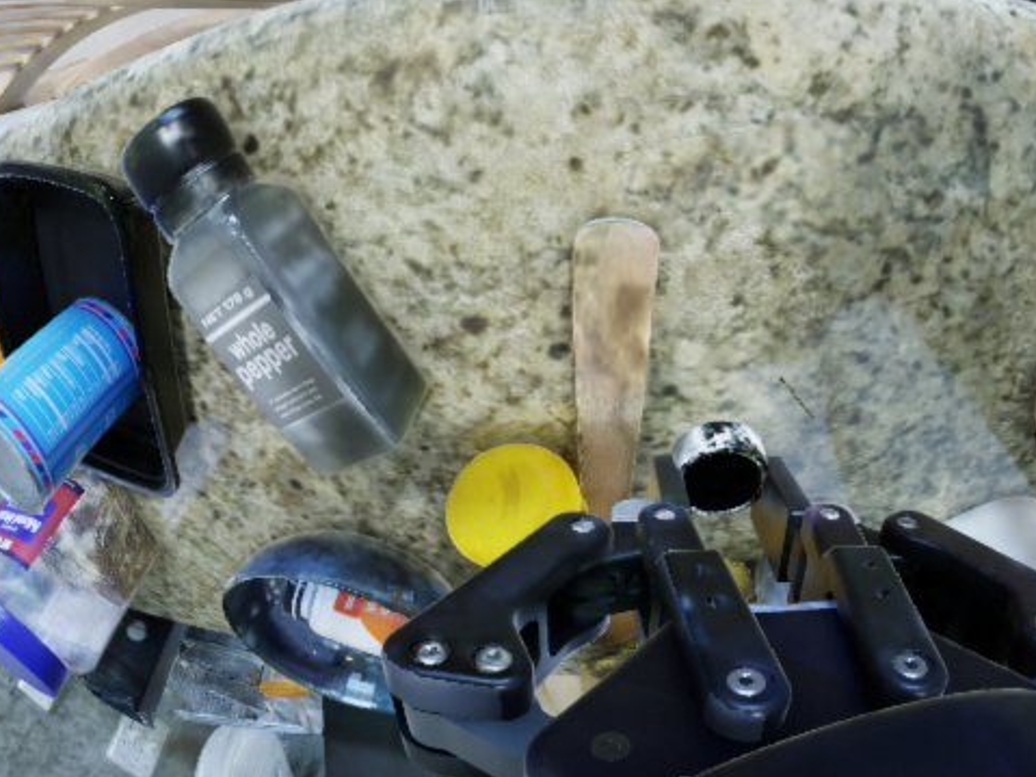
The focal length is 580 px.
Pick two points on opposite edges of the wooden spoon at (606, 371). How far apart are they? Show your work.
Physical size ≈ 3.2 cm
Edge pixels: (575, 371), (646, 371)
Size in the image = 646 - 575 = 71 px
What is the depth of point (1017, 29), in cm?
16.9
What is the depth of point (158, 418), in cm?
25.4
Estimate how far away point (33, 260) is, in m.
0.24
